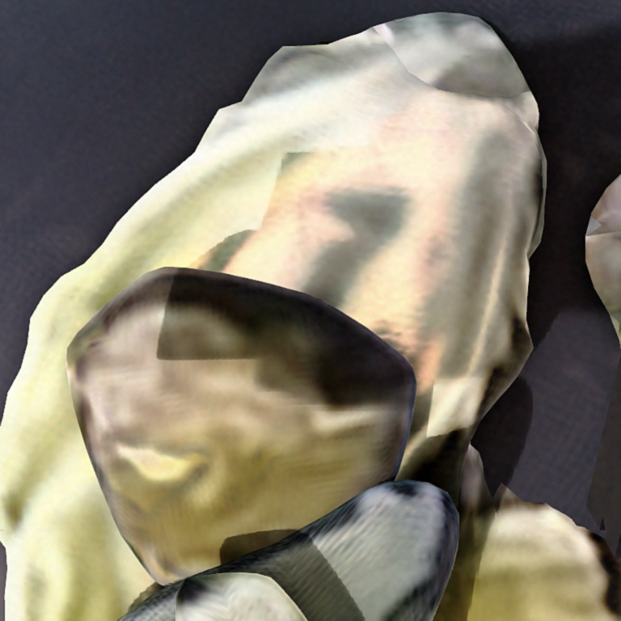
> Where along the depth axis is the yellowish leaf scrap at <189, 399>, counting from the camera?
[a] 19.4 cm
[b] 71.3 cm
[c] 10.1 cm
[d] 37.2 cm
c
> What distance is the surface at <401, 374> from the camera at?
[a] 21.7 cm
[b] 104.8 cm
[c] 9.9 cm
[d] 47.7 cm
c
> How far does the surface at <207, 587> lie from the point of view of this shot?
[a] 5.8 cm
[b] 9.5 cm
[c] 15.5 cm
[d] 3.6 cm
b
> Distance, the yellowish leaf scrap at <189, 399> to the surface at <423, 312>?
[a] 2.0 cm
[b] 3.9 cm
b
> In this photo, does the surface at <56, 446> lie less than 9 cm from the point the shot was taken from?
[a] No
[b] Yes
a
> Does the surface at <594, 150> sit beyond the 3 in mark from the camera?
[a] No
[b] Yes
b
